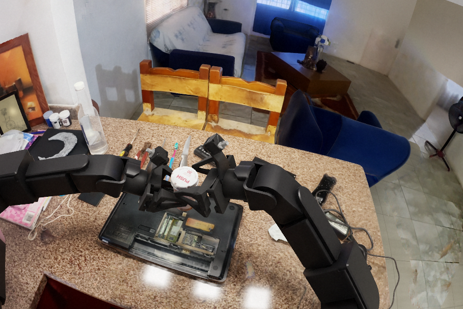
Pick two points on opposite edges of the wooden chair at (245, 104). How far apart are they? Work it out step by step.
Physical span: about 37.5 cm
Edge pixels: (208, 98), (280, 111)
Apparent span = sqrt((280 - 208)^2 + (111 - 98)^2) = 73 px
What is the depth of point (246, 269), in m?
0.564
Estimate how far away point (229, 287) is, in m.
0.533
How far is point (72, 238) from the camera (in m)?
0.581
